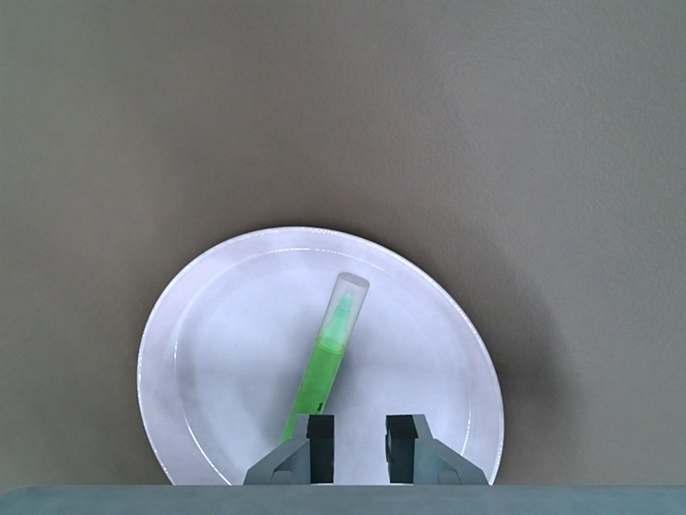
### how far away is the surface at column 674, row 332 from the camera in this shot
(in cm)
17.7cm or so.

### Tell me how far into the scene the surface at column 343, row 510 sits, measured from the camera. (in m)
Around 0.097m.

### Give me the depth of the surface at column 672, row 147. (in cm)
It's about 16.4cm away.

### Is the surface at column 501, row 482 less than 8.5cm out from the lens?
No.

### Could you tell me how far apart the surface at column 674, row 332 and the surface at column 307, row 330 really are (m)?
My estimate is 0.166m.

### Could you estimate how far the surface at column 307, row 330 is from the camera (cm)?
It's 20.8cm away.

